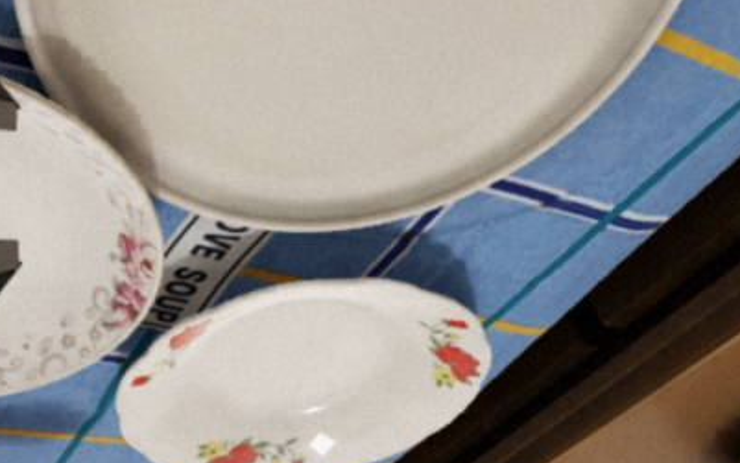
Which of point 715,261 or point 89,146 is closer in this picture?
point 89,146

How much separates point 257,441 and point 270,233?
0.501 feet

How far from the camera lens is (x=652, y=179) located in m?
0.345

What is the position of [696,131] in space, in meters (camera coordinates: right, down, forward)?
(0.129, -0.041, 0.328)

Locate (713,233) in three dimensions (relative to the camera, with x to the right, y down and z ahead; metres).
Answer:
(0.165, 0.001, 0.400)

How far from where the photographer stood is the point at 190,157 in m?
0.265

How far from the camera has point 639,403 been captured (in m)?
0.409

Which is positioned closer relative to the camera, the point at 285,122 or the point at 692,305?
the point at 285,122

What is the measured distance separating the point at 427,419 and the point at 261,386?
91 millimetres

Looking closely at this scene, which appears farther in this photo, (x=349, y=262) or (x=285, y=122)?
(x=349, y=262)

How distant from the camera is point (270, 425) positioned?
1.339 feet

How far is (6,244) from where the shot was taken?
0.482 feet

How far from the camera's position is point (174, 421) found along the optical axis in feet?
1.206

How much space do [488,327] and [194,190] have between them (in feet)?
0.626

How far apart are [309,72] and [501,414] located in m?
0.315

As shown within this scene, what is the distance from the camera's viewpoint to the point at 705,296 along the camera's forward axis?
39.4 centimetres

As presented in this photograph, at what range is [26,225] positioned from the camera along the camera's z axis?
263 millimetres
